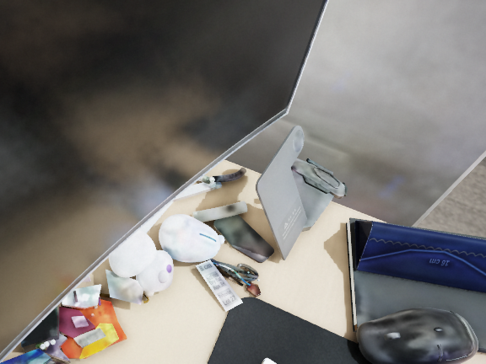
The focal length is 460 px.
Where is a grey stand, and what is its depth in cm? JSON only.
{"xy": [291, 177], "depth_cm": 55.4}
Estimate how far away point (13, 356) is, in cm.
50.8
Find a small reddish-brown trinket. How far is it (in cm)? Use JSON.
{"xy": [251, 289], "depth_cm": 55.5}
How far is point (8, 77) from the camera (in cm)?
22.8
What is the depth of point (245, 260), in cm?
58.2
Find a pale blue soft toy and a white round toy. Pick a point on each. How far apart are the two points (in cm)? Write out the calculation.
Pale blue soft toy: pixel (199, 239), depth ≈ 55.0 cm
White round toy: pixel (126, 259), depth ≈ 51.8 cm
Offset across the image ≈ 8.5 cm
Depth offset = 55.0 - 51.8 = 3.2 cm
Straight-line distance = √(offset across the image² + depth offset²) = √(8.5² + 3.2²) = 9.1 cm
